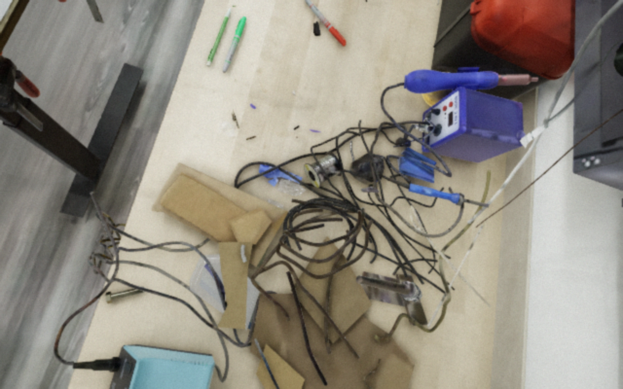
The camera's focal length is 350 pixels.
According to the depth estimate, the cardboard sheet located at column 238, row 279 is 0.587 m from the camera.
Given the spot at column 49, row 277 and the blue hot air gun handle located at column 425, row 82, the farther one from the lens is the spot at column 49, row 277.
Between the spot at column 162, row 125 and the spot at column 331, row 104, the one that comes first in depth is the spot at column 162, row 125.
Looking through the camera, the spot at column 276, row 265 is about 0.624 m away.
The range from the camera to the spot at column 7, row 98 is 0.654 m.
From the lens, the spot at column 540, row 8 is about 0.670 m away.
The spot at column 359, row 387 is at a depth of 0.639 m.
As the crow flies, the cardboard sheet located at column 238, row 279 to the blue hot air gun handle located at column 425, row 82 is 0.538 m.
